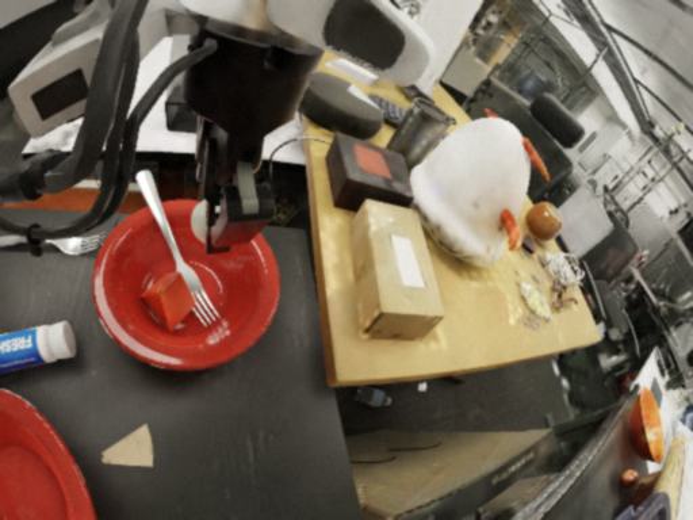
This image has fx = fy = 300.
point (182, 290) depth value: 250 millimetres
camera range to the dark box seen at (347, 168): 390 millimetres
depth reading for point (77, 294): 223 millimetres
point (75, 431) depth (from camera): 157 millimetres
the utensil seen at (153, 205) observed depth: 262 millimetres
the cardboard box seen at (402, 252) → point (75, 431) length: 391 millimetres
